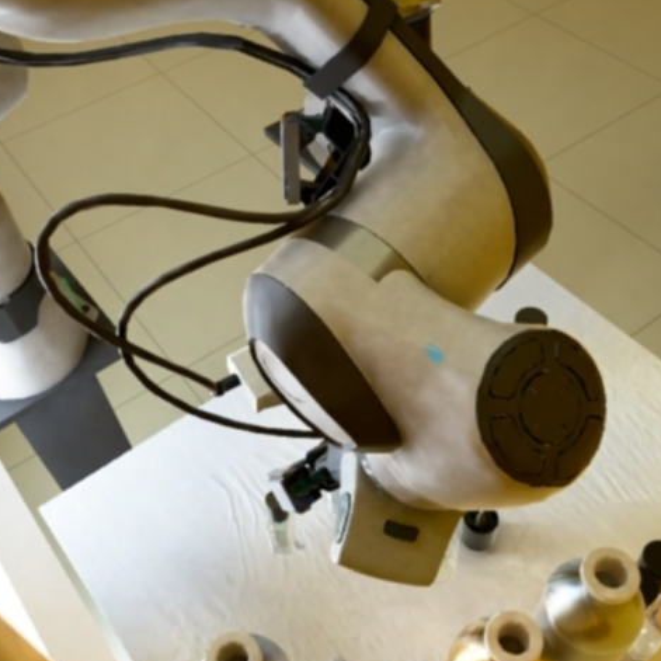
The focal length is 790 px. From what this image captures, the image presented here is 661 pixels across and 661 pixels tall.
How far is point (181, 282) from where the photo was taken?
6.979ft

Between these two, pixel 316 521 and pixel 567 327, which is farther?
pixel 567 327

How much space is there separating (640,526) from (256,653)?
1.410 ft

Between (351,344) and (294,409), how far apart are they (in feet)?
0.234

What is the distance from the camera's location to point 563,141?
2410mm

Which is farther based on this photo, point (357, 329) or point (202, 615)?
point (202, 615)

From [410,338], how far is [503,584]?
0.441 metres

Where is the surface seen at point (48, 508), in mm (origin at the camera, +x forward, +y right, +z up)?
(784, -285, -180)

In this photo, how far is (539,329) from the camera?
0.344 m

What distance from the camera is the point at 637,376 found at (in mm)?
845

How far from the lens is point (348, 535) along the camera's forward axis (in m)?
0.456

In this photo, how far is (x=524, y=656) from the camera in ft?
1.560

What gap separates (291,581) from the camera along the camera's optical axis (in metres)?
0.720

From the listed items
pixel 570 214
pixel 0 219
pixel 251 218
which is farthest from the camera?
pixel 570 214

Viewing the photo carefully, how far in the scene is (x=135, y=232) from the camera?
2.269m

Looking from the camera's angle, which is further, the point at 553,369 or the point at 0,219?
the point at 0,219

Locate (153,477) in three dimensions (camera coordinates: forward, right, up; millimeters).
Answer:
(800, -182, -151)

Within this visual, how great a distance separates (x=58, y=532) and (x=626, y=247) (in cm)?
175.5

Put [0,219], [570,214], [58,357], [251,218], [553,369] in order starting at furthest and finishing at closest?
[570,214] > [58,357] > [0,219] > [251,218] > [553,369]

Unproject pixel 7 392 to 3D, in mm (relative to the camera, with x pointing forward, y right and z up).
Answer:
(853, -353, -68)

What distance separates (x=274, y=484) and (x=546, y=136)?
209.8 cm

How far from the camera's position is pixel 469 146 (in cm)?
39.3

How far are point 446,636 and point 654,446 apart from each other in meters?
0.290
